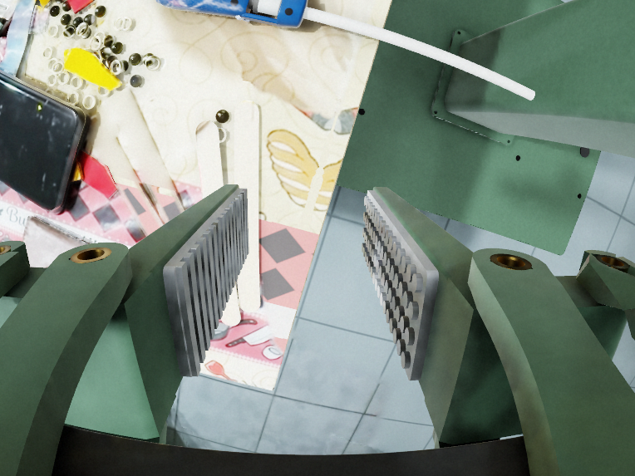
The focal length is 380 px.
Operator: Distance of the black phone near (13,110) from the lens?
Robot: Roughly 0.193 m.
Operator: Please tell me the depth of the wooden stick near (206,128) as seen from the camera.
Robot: Roughly 0.213 m.
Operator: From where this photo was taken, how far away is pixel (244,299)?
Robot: Roughly 0.250 m.
